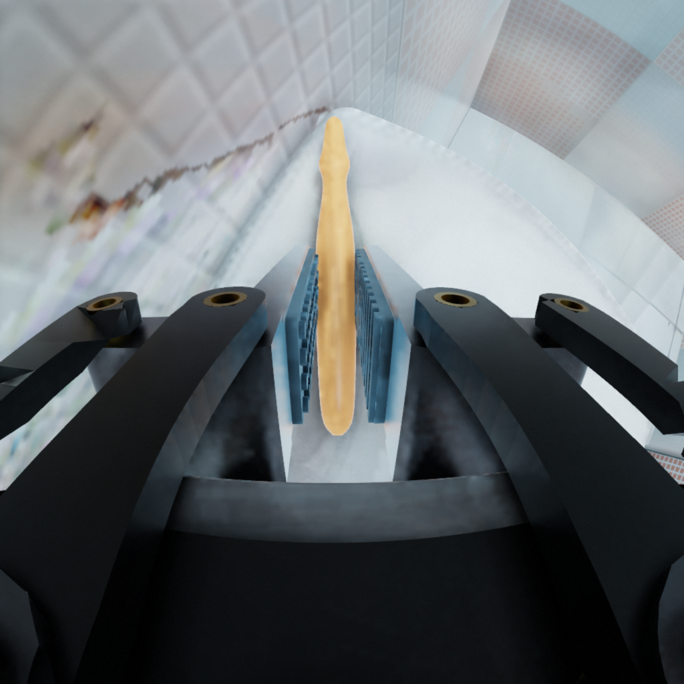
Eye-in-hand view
I'd like the distance from the camera to pixel 211,55. 6.9cm.
Estimate the distance between the camera and pixel 330,419. 10.6cm.
hey which is further back, pixel 346,536 or pixel 360,328 Pixel 360,328.
